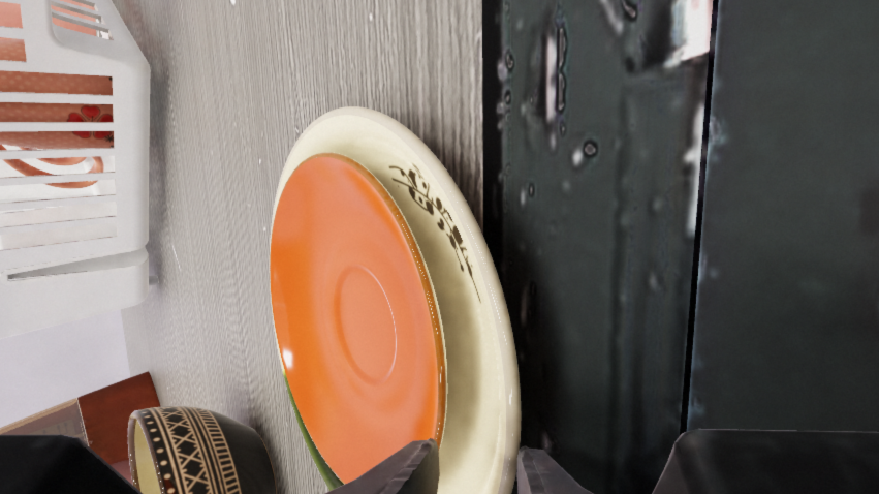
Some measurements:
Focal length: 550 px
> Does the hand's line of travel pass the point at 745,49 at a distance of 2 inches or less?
nope
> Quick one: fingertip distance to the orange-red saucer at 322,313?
4.5 inches
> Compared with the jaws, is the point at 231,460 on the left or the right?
left
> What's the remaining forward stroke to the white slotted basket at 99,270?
10.8 inches
